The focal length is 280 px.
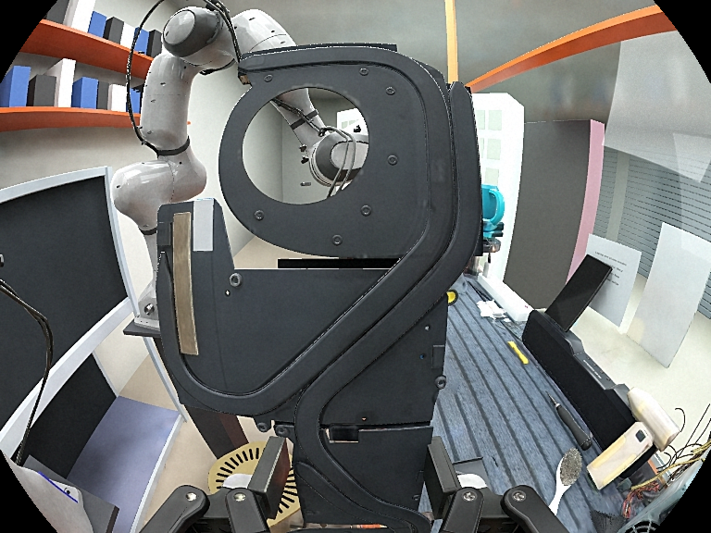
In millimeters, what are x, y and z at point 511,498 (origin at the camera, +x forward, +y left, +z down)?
(61, -55, 82)

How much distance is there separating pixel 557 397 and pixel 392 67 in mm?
572

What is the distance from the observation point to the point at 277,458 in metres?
0.095

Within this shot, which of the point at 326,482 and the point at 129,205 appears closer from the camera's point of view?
the point at 326,482

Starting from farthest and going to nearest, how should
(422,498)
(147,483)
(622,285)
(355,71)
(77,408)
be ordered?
(77,408) > (147,483) > (622,285) > (422,498) > (355,71)

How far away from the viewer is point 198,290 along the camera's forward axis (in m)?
0.100

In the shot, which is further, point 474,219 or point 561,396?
point 561,396

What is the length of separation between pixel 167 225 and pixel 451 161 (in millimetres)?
118

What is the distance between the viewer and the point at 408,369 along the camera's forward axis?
103mm

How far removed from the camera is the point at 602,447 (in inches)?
9.79

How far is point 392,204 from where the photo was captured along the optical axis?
0.320 ft

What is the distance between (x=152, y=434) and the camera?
0.858 meters

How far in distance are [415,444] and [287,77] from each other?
16.9 centimetres

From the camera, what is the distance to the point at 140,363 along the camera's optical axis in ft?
4.336

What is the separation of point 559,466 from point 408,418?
38.1 cm

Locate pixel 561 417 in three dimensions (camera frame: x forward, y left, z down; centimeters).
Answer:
(32.8, -35.3, 26.0)

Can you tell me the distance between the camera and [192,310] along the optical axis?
0.100 metres
